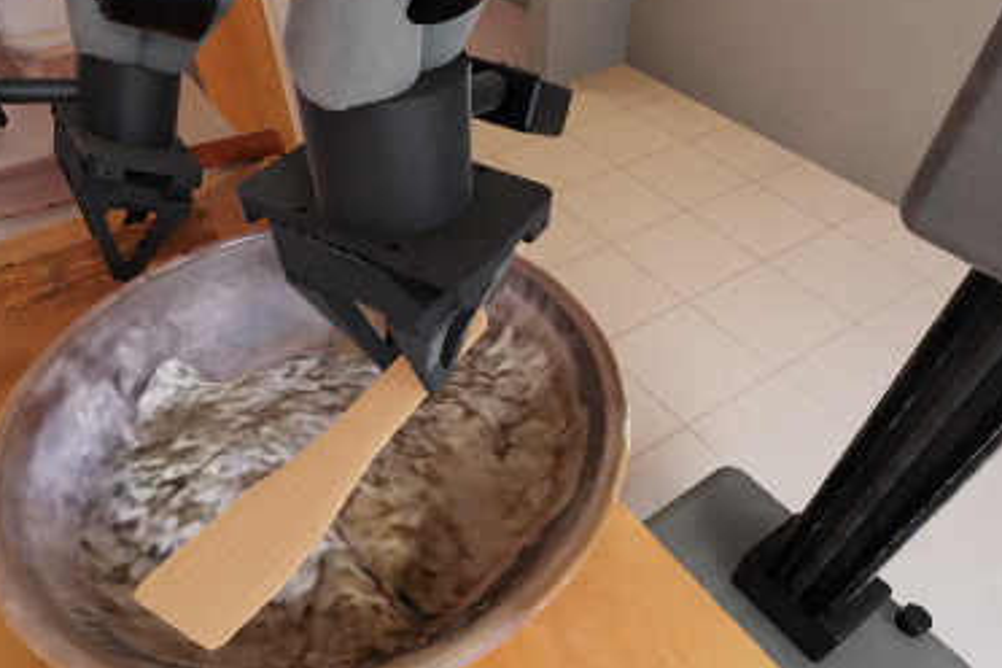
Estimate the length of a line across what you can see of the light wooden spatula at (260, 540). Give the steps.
True size ≈ 13.8 cm
Opposite edges: (169, 624), (425, 392)
Apparent size = √((425 − 169)² + (624 − 392)²) = 345 px
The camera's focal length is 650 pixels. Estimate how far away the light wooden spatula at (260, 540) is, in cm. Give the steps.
Distance = focal length × true size ÷ apparent size = 650 × 13.8 ÷ 345 = 26.0 cm
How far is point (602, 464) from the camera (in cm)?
30.6
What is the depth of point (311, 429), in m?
0.359
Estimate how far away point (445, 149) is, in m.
0.209
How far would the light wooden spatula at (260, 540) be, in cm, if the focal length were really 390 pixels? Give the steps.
Distance = focal length × true size ÷ apparent size = 390 × 13.8 ÷ 345 = 15.6 cm
